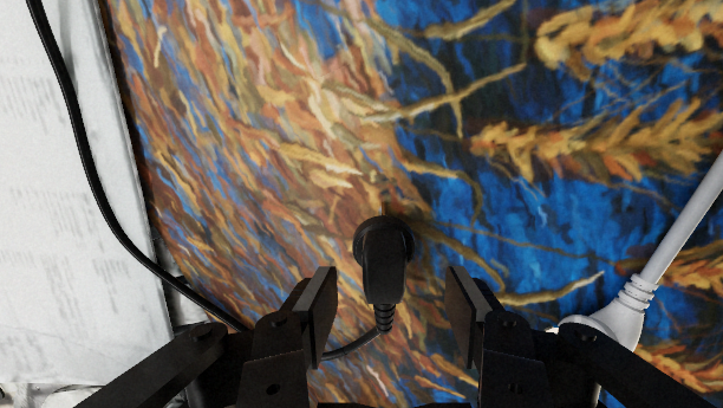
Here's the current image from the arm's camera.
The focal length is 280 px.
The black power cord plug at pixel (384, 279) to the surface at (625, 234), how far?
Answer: 12.7 cm
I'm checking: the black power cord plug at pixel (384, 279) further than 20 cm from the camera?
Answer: no
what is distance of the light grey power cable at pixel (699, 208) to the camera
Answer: It's about 11.0 cm away.
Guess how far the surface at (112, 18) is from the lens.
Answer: It's 18.3 cm away.
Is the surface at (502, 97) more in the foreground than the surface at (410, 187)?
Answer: yes
